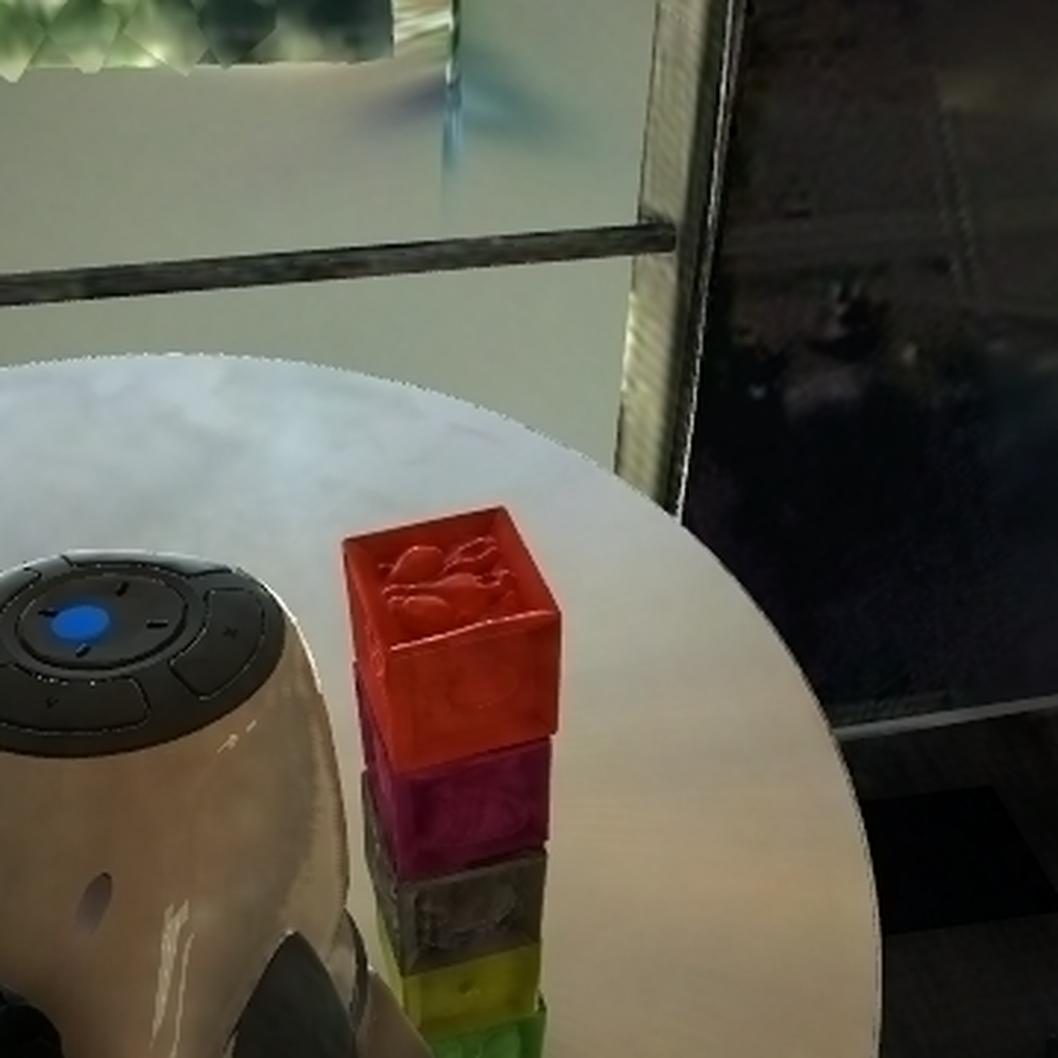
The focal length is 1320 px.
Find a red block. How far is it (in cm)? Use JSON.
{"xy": [445, 601], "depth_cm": 39.5}
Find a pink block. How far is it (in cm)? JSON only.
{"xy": [477, 794], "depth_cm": 43.1}
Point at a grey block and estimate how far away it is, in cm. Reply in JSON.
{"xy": [415, 921], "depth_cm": 45.9}
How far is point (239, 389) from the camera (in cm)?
104.4
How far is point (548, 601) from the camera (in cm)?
39.1
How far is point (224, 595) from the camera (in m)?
0.256
